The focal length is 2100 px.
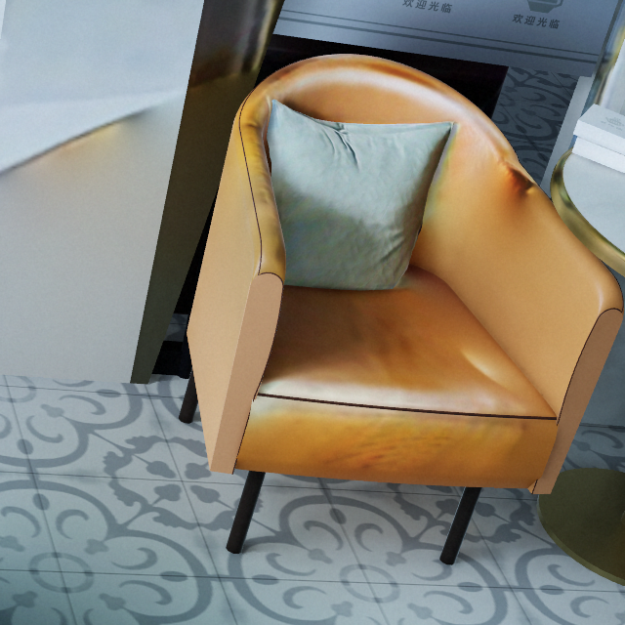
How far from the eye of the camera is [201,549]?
3.893 meters

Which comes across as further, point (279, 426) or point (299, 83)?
point (299, 83)

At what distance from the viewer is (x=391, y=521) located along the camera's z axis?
414.3 centimetres

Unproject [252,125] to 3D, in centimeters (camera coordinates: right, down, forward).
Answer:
(-11.2, -34.7, 389.5)

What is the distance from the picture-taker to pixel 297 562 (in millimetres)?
3939

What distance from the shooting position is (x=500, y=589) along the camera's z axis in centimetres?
403.9

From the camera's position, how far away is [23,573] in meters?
3.688

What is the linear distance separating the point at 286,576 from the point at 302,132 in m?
0.836

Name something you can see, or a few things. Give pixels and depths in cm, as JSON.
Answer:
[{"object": "white box", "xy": [594, 119], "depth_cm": 411.7}, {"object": "pale green cushion", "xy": [353, 218], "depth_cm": 400.0}, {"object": "armchair", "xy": [406, 361], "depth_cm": 384.3}]

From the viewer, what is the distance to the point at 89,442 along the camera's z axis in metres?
4.103

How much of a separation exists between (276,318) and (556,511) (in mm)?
1000

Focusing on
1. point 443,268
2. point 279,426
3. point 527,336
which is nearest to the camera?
point 279,426

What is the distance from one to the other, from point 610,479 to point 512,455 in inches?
26.98

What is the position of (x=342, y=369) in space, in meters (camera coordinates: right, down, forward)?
(0.053, 0.102, 3.755)

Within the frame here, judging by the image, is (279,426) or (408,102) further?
(408,102)

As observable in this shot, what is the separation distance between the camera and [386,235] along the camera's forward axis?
13.294 feet

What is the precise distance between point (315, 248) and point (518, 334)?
417 millimetres

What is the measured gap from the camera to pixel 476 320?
4082 mm
